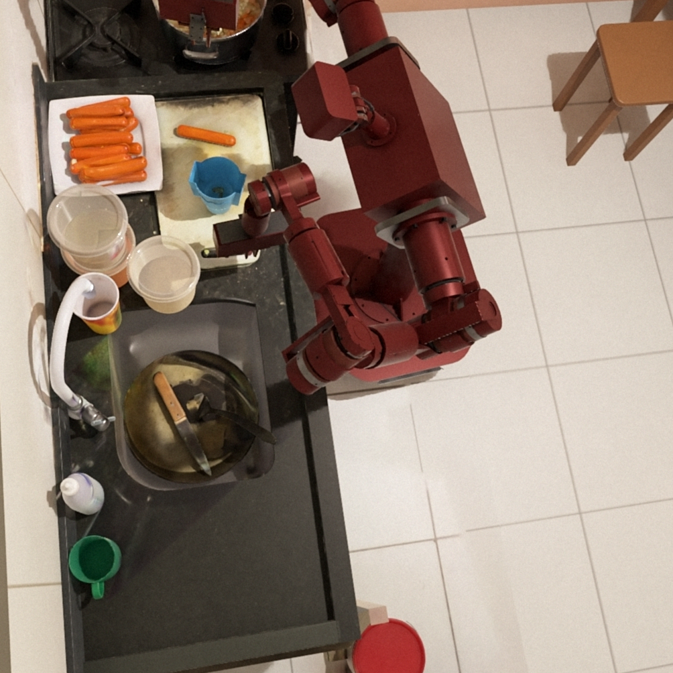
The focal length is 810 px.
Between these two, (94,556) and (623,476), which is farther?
(623,476)

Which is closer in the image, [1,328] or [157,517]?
[1,328]

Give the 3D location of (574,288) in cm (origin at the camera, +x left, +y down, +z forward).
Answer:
(-84.5, -17.1, 289.2)

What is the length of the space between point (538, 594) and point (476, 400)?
2.120 feet

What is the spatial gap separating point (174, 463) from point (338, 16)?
3.253 feet

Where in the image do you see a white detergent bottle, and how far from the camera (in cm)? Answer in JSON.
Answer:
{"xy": [88, 499], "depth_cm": 139.6}

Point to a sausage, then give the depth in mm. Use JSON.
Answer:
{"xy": [127, 179], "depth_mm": 1675}

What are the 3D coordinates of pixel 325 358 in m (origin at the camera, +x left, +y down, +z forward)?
(0.017, 0.033, 1.246)

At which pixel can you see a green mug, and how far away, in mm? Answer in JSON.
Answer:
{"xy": [93, 560], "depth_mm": 1491}

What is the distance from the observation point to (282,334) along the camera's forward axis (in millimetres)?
1655

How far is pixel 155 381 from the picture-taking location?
1.71 metres

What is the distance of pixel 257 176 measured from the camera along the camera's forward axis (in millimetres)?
1737

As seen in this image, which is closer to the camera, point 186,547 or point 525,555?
point 186,547

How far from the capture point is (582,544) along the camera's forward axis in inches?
104.00

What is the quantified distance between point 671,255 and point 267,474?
2.03 m

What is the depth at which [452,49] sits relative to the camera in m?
3.11

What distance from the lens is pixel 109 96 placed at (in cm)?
172.8

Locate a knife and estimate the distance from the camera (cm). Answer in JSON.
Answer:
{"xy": [178, 410], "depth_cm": 169.2}

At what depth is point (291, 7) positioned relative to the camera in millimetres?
1983

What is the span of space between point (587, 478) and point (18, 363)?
2007 mm

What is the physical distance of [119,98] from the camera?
171.0 cm
